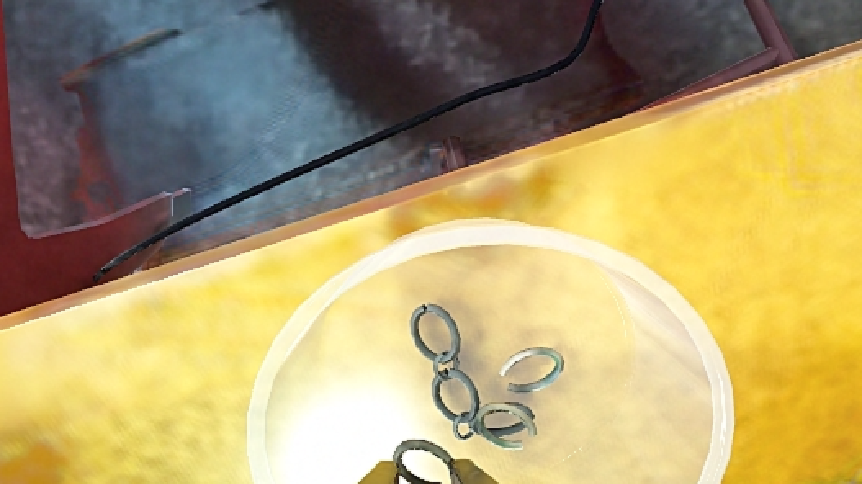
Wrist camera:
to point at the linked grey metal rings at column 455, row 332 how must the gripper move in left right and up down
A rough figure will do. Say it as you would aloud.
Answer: One centimetre right, three centimetres up.
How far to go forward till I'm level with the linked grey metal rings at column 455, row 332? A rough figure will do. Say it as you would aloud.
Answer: Two centimetres.
